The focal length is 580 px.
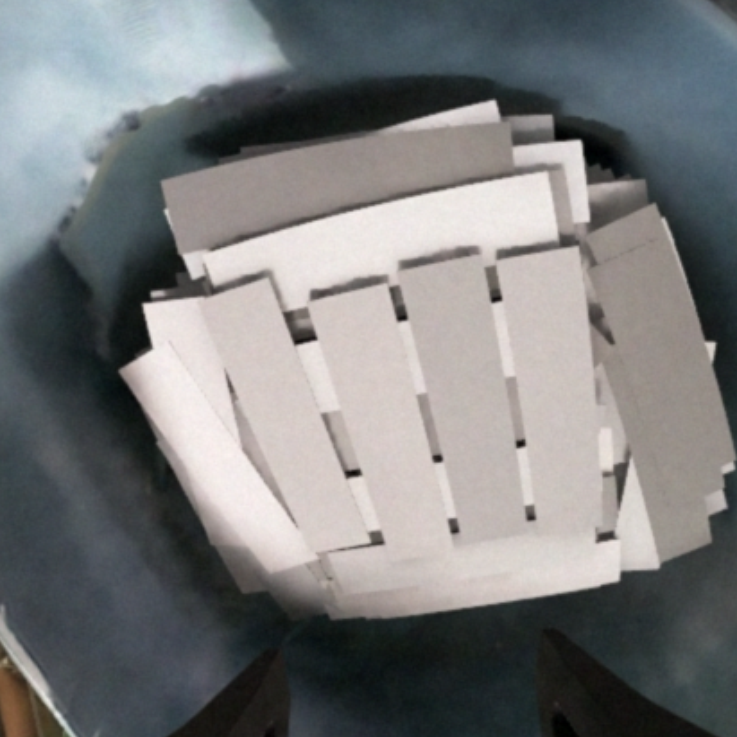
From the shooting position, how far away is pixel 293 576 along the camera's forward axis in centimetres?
33.6

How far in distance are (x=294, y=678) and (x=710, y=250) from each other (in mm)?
367

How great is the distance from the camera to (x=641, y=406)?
0.874ft

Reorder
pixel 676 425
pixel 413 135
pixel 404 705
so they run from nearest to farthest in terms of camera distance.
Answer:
pixel 413 135 < pixel 676 425 < pixel 404 705

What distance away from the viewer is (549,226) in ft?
0.763

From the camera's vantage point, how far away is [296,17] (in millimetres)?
170

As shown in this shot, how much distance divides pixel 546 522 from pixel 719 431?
108mm

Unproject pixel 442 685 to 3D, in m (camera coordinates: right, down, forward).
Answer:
(0.048, 0.207, 0.339)

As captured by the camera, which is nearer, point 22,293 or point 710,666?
point 22,293

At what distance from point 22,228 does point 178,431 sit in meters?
0.143

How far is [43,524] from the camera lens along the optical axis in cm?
20.8

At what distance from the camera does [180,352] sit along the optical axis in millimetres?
278

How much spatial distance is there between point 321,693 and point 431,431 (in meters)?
0.193

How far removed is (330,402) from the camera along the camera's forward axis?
10.71 inches

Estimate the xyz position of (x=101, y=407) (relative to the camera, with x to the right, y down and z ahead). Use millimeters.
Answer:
(-141, 18, 285)

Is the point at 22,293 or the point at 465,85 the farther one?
the point at 465,85

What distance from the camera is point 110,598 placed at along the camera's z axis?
0.232 m
